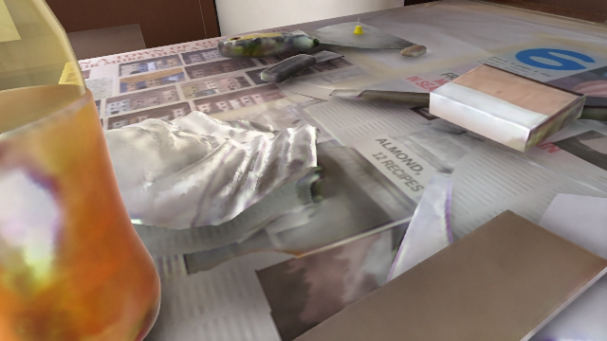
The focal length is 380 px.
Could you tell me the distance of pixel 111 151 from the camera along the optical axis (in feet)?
0.63

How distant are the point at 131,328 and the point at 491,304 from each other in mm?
130

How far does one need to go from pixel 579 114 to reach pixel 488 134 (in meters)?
0.06

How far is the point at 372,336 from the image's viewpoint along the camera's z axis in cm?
13.3

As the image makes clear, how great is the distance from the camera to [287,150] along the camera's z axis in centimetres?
20.3

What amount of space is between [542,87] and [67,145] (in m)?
0.27

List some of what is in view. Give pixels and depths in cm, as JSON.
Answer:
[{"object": "small block", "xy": [484, 106], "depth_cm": 24.1}, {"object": "wooden handled chisel", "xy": [374, 97], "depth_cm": 30.9}, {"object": "small dark scraper", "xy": [284, 67], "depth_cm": 36.6}, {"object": "wide gray scraper", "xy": [279, 44], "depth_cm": 43.0}, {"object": "small brown chunk", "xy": [415, 51], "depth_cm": 40.3}, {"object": "large white cloth", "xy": [203, 175], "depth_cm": 18.8}]

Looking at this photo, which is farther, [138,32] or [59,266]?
[138,32]

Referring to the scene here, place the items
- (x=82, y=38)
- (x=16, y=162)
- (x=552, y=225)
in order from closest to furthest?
(x=16, y=162) → (x=552, y=225) → (x=82, y=38)

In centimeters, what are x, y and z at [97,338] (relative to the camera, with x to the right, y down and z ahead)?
(-6.7, 5.5, 12.4)

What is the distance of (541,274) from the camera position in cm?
14.9

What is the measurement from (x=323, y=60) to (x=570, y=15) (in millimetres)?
350

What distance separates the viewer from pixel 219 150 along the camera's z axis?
0.651 ft

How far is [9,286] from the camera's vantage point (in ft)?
0.35

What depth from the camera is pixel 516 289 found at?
144mm

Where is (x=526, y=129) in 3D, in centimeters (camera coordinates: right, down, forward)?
(12.8, -2.4, 21.8)

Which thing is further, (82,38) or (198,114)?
(82,38)

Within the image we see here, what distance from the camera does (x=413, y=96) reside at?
0.30 meters
